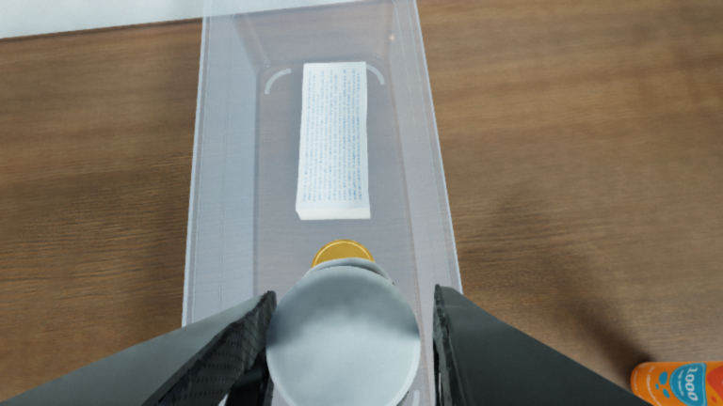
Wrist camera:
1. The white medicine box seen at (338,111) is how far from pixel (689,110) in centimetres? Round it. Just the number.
28
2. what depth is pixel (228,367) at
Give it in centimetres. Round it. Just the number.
6
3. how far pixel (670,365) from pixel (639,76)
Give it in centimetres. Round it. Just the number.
23
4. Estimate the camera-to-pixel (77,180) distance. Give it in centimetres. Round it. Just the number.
35
